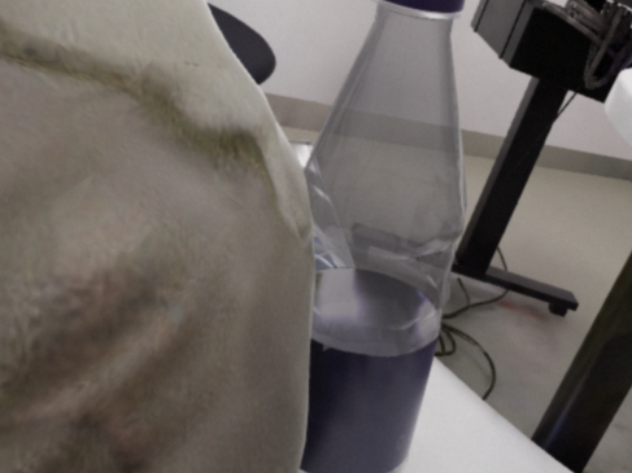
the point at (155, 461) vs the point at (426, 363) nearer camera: the point at (155, 461)
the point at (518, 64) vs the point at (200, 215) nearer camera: the point at (200, 215)
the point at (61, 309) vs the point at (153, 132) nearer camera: the point at (61, 309)
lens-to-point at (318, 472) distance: 0.333 m
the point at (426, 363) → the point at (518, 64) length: 1.264 m
